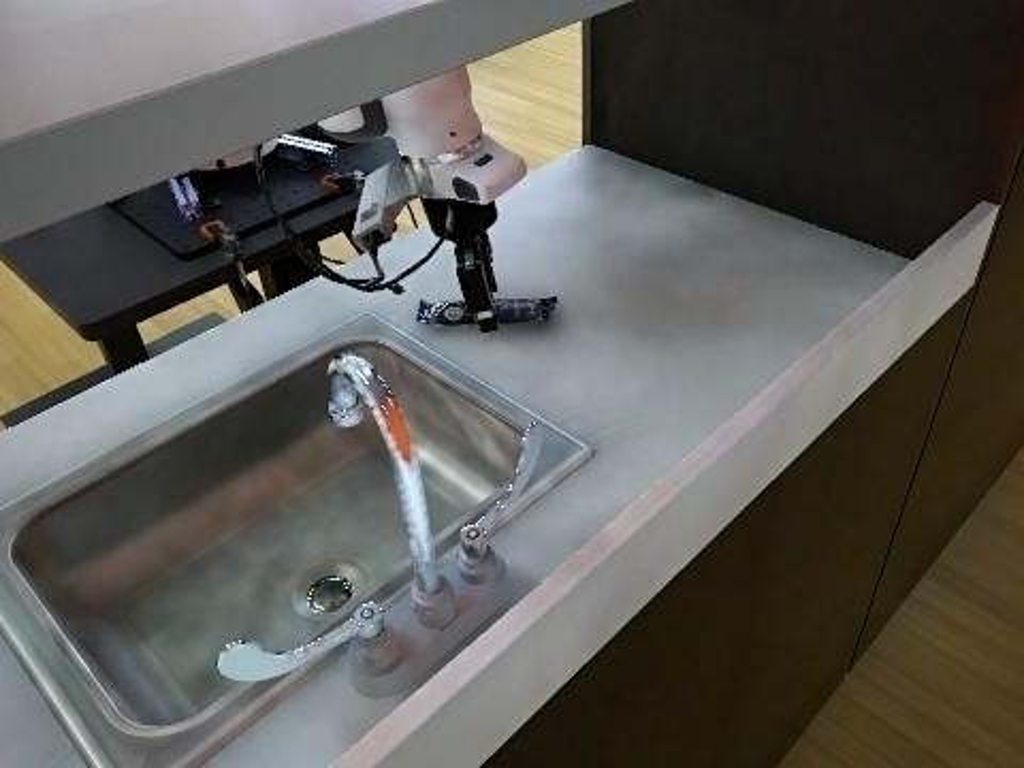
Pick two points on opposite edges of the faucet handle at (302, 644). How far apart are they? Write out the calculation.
Real size ≈ 11.5 cm
Edges: (218, 669), (383, 622)
Size in pixels = √((383 − 218)² + (669 − 622)²) = 172 px
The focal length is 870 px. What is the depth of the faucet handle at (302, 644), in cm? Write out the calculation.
Distance from the camera = focal length × real size ÷ size in pixels = 870 × 11.5 ÷ 172 = 58.2 cm
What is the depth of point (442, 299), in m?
1.06
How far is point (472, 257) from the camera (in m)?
0.92
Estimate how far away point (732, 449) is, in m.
0.70
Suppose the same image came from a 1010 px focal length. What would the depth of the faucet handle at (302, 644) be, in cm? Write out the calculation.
Distance from the camera = focal length × real size ÷ size in pixels = 1010 × 11.5 ÷ 172 = 67.5 cm
